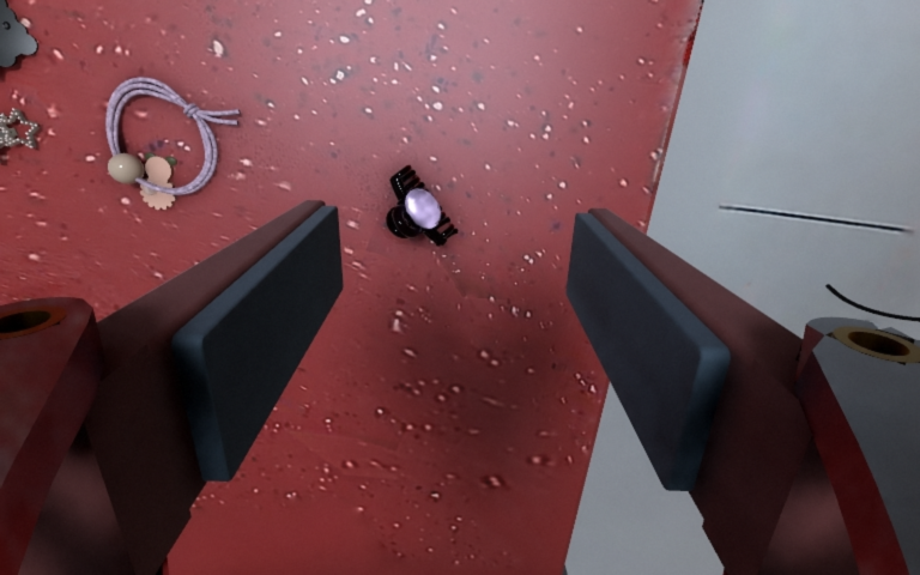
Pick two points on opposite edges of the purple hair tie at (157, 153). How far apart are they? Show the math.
Real size ~ 5.6 cm
Endpoints: (142, 198), (179, 95)
Size in pixels = sqrt((179 - 142)**2 + (198 - 95)**2) = 109 px
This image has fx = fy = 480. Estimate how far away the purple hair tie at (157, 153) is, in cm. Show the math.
Distance = focal length * real size / size in pixels = 480 * 5.6 / 109 = 24.7 cm
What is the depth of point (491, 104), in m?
0.233
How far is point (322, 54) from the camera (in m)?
0.225
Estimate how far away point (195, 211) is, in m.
0.246
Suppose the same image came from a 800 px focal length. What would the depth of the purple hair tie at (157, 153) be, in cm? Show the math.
Distance = focal length * real size / size in pixels = 800 * 5.6 / 109 = 41.1 cm
